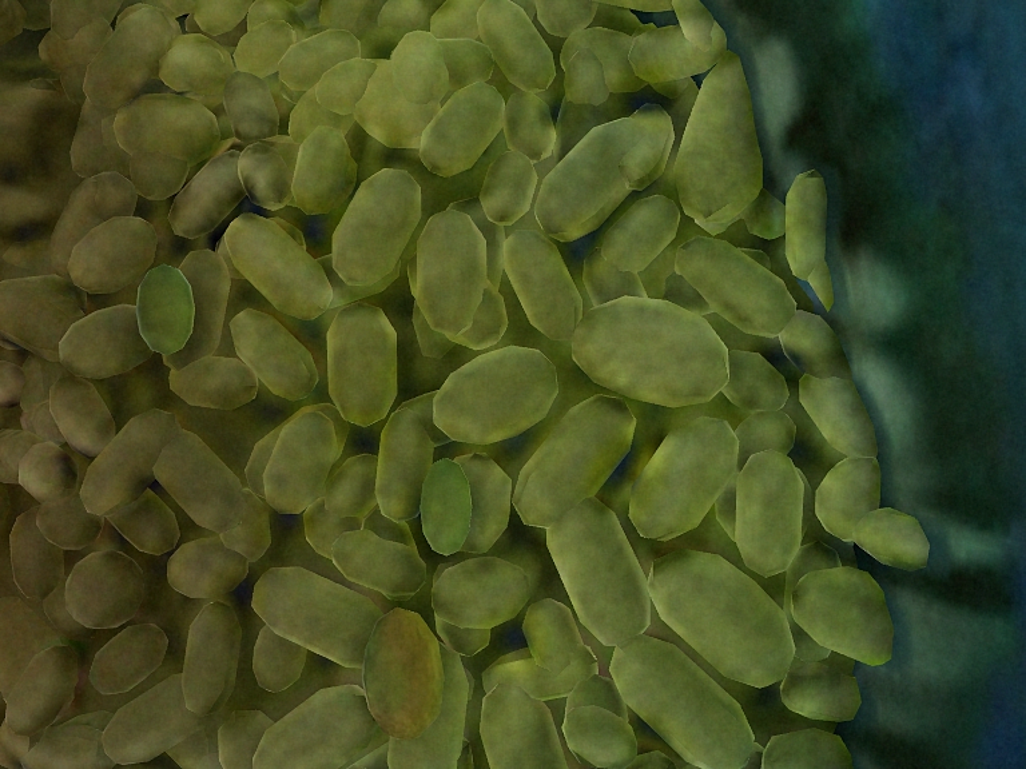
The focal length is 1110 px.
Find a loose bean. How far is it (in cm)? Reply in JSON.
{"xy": [396, 685], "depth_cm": 13.3}
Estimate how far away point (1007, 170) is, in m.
0.099
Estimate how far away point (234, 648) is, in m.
0.148
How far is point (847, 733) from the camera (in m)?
0.132
